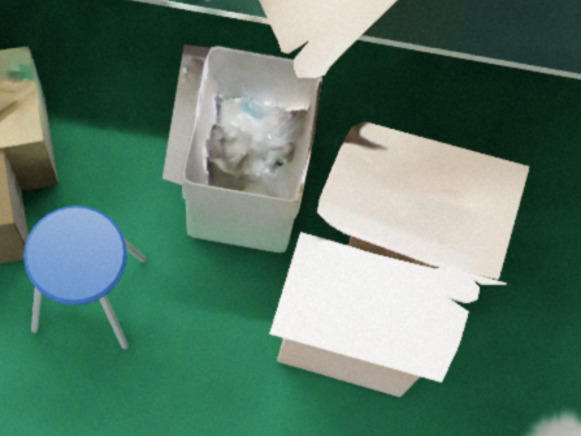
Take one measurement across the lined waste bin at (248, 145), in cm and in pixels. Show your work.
Real span ≈ 42.3 cm
Edge pixels: (169, 136), (309, 159)
Span in pixels = √((309 − 169)² + (159 − 136)²) = 142 px
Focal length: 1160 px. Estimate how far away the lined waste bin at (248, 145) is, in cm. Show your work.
Depth = focal length × real span / span in pixels = 1160 × 42.3 / 142 = 345.5 cm
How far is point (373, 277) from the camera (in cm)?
342.1
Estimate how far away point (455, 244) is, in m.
3.461
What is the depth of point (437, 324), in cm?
339.0
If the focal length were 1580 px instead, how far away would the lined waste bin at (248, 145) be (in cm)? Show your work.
Depth = focal length × real span / span in pixels = 1580 × 42.3 / 142 = 470.7 cm
